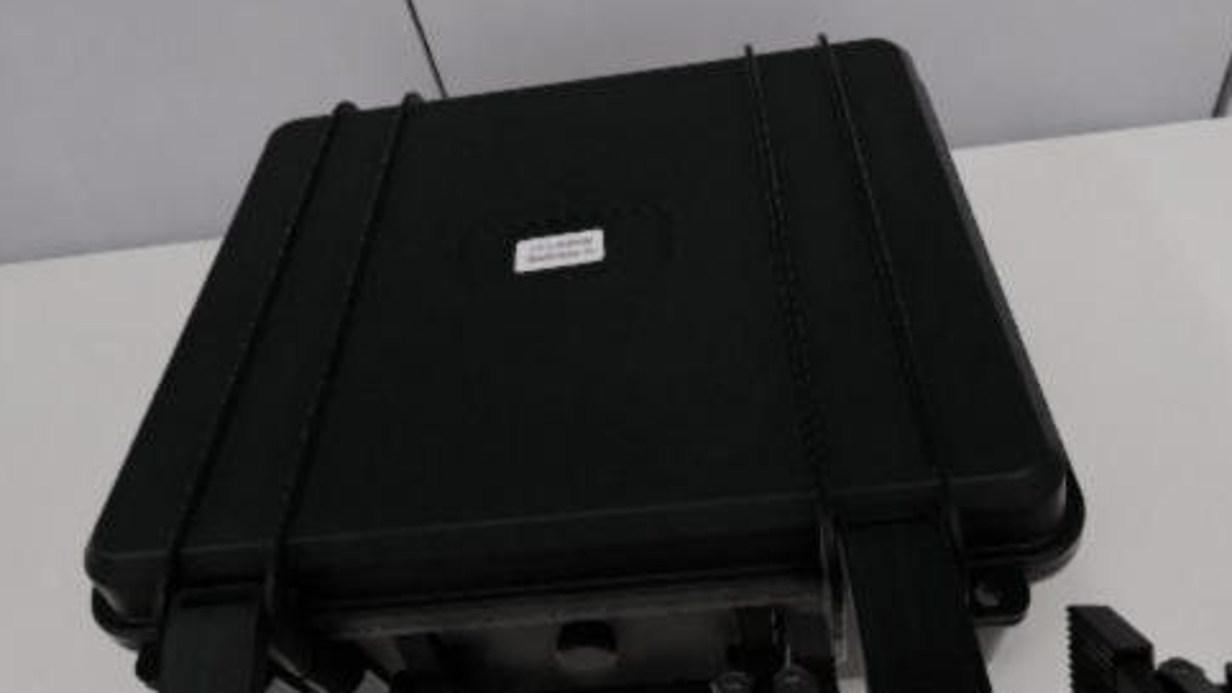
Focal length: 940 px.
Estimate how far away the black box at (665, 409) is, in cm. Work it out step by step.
True size ≈ 25.7 cm
Edge pixels: (118, 473), (1032, 367)
Size in pixels = √((1032 − 118)² + (473 − 367)²) = 920 px
Distance from the camera = focal length × true size / size in pixels = 940 × 25.7 / 920 = 26.3 cm
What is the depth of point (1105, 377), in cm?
39.1
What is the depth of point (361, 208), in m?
0.339
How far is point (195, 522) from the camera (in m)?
0.253
